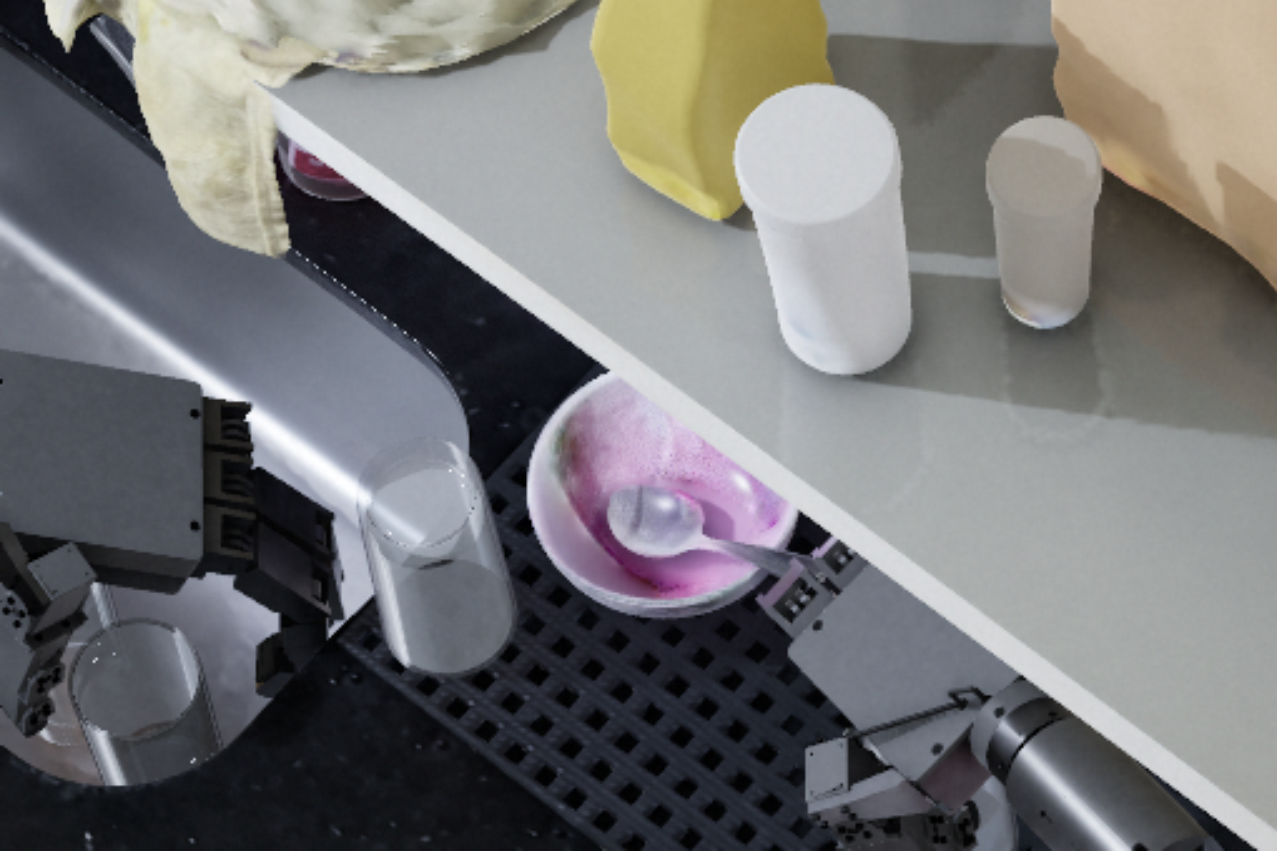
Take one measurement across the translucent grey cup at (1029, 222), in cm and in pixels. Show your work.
Real size ≈ 3.8 cm
Edge pixels: (993, 222), (1093, 222)
Size in the image = 1093 - 993 = 100 px
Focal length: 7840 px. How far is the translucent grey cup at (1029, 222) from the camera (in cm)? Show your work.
Distance from the camera = focal length * real size / size in the image = 7840 * 3.8 / 100 = 297.9 cm
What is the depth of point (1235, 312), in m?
3.070
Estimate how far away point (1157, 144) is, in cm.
304.4
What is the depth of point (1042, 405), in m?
3.054
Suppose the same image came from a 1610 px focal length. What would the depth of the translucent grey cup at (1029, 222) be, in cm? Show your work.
Distance from the camera = focal length * real size / size in the image = 1610 * 3.8 / 100 = 61.2 cm
